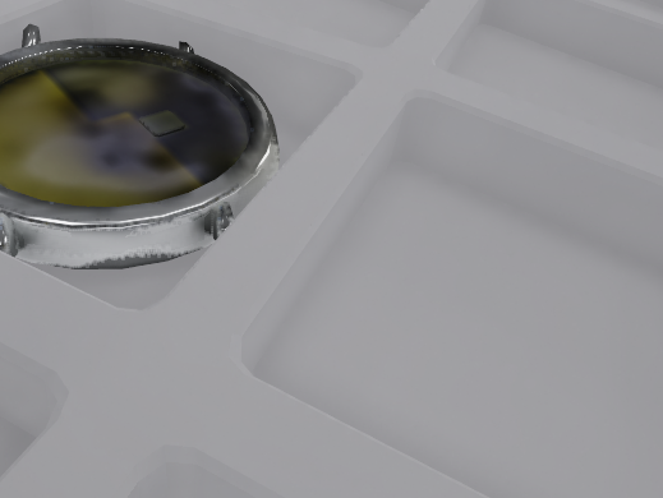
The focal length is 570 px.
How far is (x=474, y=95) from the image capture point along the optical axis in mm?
101

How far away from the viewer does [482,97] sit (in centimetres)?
10.1

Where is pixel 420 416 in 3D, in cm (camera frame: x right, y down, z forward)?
(1.1, 2.1, 7.3)

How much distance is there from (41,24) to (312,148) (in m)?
0.066

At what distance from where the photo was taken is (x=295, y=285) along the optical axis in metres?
0.076

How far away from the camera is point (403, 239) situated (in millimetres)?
94

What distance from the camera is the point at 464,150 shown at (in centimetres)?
10.3

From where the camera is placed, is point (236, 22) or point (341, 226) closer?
point (341, 226)

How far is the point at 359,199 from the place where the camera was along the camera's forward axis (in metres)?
0.094

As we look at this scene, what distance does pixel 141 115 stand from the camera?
9.9 centimetres

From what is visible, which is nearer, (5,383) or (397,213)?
(5,383)

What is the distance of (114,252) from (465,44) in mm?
107

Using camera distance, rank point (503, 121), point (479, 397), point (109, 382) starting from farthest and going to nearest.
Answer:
point (503, 121) → point (479, 397) → point (109, 382)

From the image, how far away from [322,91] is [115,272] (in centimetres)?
5.1

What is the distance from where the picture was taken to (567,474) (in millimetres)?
71

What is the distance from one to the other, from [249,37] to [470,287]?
0.063 m

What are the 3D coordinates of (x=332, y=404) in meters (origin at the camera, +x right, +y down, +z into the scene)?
(0.000, 0.019, 0.072)

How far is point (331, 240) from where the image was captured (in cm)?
8.6

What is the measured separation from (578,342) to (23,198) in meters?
0.082

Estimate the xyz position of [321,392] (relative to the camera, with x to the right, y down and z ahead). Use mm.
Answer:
(-1, 18, 72)

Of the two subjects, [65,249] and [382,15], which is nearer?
[65,249]

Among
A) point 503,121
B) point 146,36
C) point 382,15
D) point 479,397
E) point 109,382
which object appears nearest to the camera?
point 109,382

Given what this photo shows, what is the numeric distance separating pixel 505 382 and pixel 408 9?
0.123 meters
